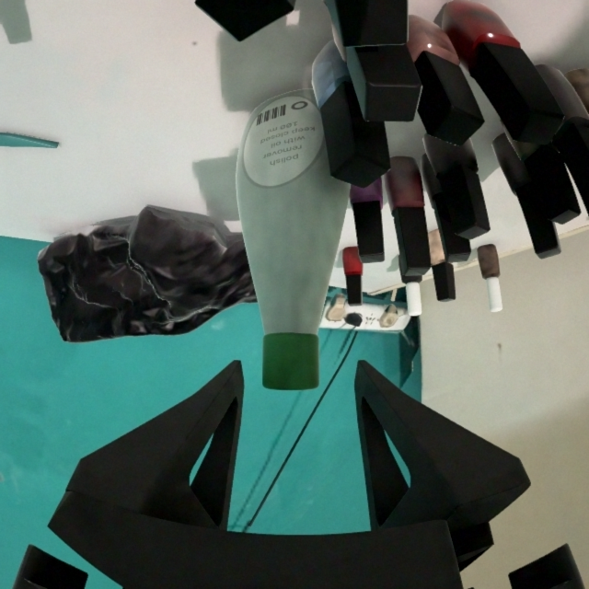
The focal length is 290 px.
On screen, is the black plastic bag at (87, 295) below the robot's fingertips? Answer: No.
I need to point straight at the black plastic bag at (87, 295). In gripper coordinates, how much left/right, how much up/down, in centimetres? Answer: Aligning the claw with the black plastic bag at (87, 295) in the gripper frame takes 23.3 cm to the left and 4.6 cm down.
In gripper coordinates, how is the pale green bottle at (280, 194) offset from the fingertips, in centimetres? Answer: The gripper should go 0.8 cm to the left, 6.3 cm up and 3.7 cm forward.
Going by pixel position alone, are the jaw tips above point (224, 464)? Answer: Yes.
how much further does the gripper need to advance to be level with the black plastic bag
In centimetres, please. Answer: Roughly 15.0 cm.
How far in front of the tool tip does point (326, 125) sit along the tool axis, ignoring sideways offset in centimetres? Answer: Something like 3.5 cm.
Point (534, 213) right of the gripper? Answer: yes
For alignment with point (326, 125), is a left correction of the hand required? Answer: no
